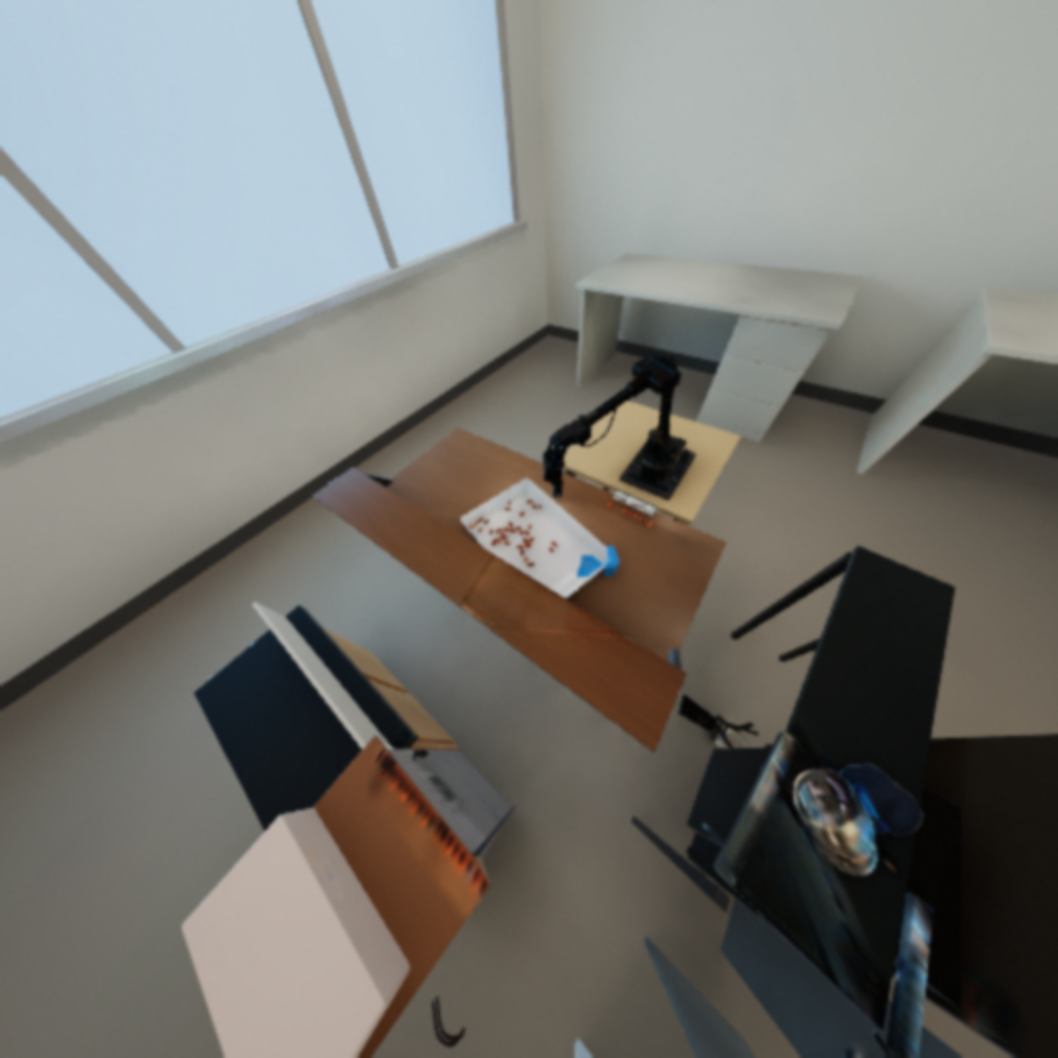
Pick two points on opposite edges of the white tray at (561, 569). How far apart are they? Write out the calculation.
Physical span ≈ 37.3 cm
Edges: (489, 500), (590, 580)
Span in the image = √((590 - 489)² + (580 - 500)²) = 129 px
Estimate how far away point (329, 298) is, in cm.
164.0
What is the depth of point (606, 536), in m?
0.846
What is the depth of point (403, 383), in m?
2.276
